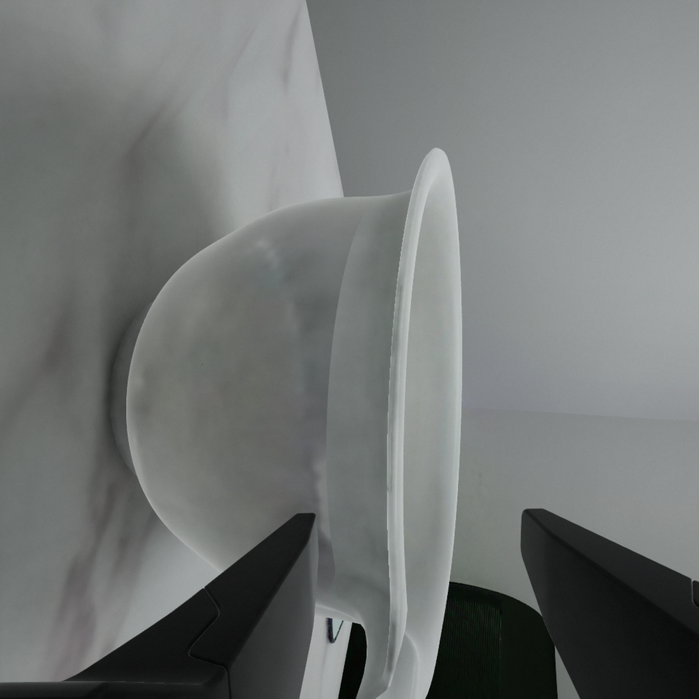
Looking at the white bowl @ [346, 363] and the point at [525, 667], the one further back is the point at [525, 667].
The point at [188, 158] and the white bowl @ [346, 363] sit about 175 mm from each other.
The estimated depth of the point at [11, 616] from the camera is 165 mm.
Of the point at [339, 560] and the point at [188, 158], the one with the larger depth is the point at [188, 158].
